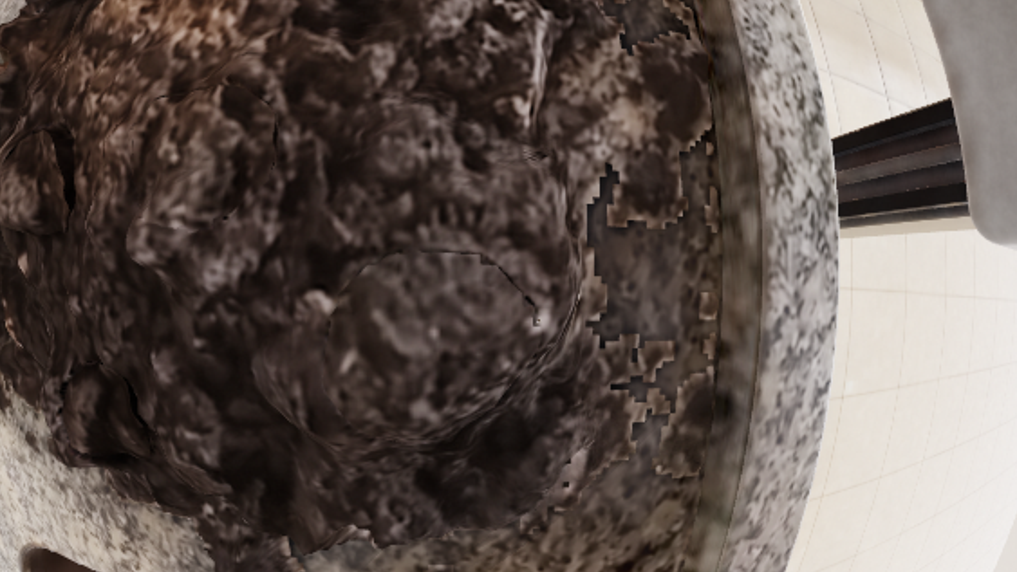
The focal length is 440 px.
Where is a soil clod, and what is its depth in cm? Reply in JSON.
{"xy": [392, 320], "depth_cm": 8.6}
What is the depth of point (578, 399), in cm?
12.4
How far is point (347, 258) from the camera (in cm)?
9.4
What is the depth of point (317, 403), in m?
0.087
